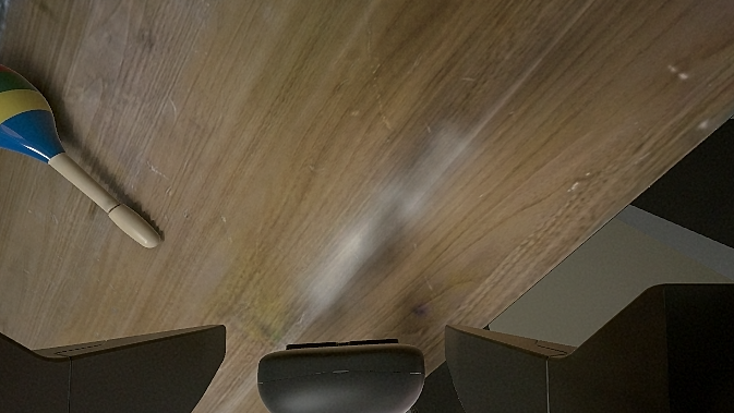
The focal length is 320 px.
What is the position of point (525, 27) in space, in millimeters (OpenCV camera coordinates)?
(98, -111, 202)

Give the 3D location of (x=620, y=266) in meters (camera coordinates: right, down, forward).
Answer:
(0.834, 0.198, 1.068)

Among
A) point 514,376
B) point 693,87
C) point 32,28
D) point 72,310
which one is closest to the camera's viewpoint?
point 514,376

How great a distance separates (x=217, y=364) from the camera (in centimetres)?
9.6

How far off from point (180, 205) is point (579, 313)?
1302 mm

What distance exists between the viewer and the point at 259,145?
0.830 ft

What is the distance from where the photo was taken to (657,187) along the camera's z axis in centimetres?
41.7

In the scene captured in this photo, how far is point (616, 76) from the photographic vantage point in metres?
0.201

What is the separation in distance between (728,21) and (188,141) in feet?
1.191

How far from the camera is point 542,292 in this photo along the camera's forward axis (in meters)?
1.136

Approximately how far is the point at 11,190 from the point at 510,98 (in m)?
0.454

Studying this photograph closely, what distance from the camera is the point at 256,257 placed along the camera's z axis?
281 millimetres

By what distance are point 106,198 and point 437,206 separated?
0.276m

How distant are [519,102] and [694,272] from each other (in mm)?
1281

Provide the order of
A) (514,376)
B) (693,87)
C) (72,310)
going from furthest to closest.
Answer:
(72,310) > (693,87) > (514,376)

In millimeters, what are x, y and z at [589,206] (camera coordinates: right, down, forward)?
(153, 0, 223)

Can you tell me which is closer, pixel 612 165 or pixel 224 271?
pixel 612 165

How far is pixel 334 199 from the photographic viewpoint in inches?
10.00

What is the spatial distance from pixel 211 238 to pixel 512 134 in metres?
0.257

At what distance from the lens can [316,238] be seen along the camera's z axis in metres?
0.266

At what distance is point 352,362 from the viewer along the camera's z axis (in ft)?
0.233

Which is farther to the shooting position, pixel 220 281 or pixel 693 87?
pixel 220 281

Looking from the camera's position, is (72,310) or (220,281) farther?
(72,310)
